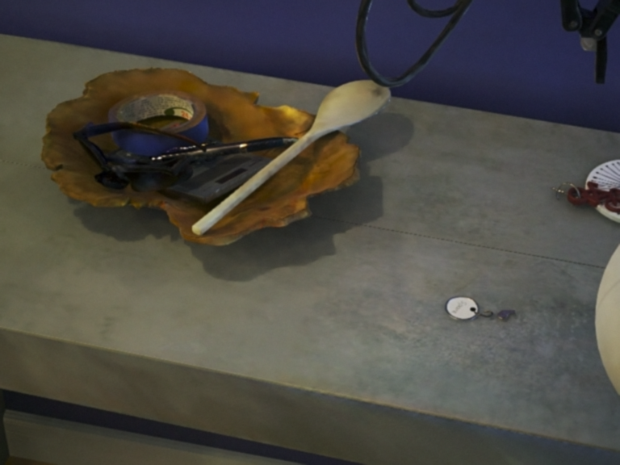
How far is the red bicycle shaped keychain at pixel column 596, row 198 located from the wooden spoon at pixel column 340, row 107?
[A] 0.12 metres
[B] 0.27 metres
B
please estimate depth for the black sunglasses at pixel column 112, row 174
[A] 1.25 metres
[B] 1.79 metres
A
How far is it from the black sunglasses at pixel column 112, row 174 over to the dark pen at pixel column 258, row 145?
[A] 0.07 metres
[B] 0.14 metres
B
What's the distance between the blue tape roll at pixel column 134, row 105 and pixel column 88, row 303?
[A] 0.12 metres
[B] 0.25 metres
B
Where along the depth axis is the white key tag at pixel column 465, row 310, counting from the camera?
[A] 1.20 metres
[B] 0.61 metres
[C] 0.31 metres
A
